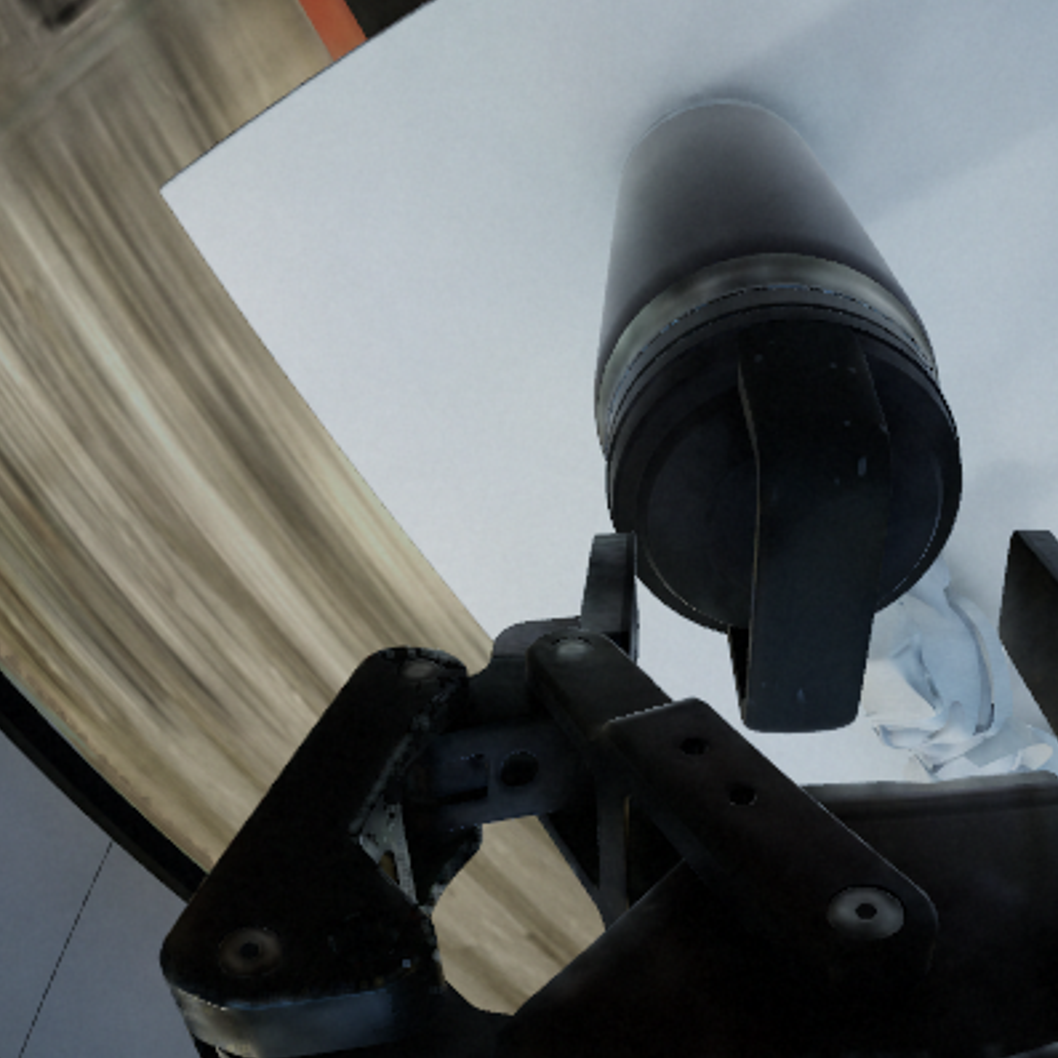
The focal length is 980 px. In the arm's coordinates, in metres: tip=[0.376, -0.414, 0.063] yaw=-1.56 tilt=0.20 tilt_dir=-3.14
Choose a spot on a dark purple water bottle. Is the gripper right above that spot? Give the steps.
Dark purple water bottle: at (720, 190)
Spot straight below the gripper: (801, 502)
Offset right in the picture ≈ -0.011 m
Offset up in the picture ≈ 0.035 m
Picture right, in the arm's axes = (cos(yaw), sin(yaw)) = (cos(-1.56), sin(-1.56)) = (0.011, -1.000)
Picture up, in the arm's axes = (-sin(yaw), cos(yaw)) = (1.000, 0.011)
Move = offset right × picture right + offset up × picture up = -0.011 × (0.011, -1.000) + 0.035 × (1.000, 0.011) = (0.035, 0.011) m
Goal = tip + move = (0.376, -0.414) + (0.035, 0.011) = (0.411, -0.403) m
Length of the move = √(0.035² + 0.011²) = 0.037 m
Lined up (within 0.02 m)? 0.037 ≥ 0.02, so no
